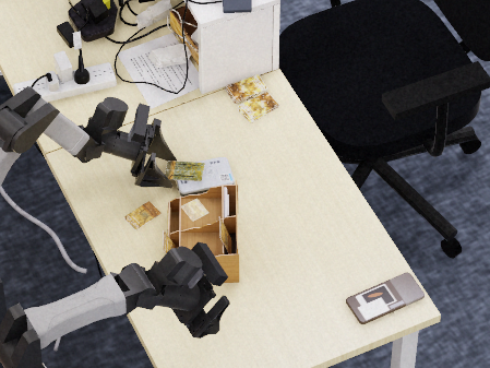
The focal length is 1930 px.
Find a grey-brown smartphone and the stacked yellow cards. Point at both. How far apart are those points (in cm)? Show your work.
Grey-brown smartphone: pixel (367, 299), depth: about 412.1 cm
Stacked yellow cards: pixel (265, 103), depth: about 451.6 cm
Gap across the image: about 45.4 cm
Depth gap = 451.6 - 412.1 = 39.5 cm
Distance = sqrt(gap across the image^2 + depth gap^2) = sqrt(45.4^2 + 39.5^2) = 60.2 cm
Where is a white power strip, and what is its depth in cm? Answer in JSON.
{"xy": [76, 78], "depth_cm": 451.4}
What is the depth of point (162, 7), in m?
4.704
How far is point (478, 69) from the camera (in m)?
4.657
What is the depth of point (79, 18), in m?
4.681
